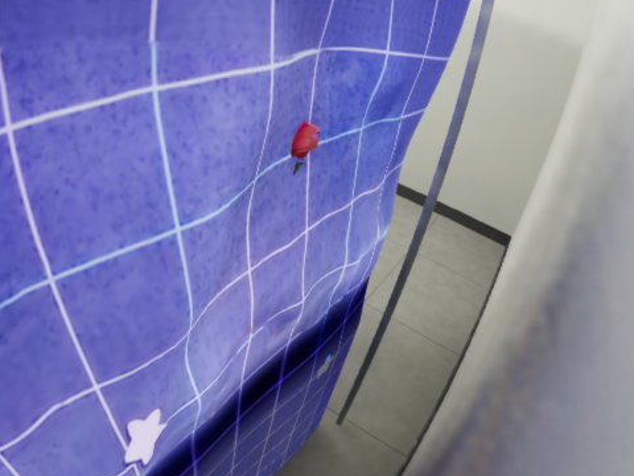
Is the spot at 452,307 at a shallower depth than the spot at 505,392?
No.
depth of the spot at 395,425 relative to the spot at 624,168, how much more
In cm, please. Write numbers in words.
Ninety-five centimetres.
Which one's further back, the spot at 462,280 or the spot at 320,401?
The spot at 462,280.
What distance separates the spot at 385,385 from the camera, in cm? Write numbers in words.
One hundred fifty centimetres.
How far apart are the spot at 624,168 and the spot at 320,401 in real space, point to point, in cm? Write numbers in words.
Eighty-eight centimetres.
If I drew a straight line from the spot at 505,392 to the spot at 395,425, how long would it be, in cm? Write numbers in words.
Ninety-three centimetres.
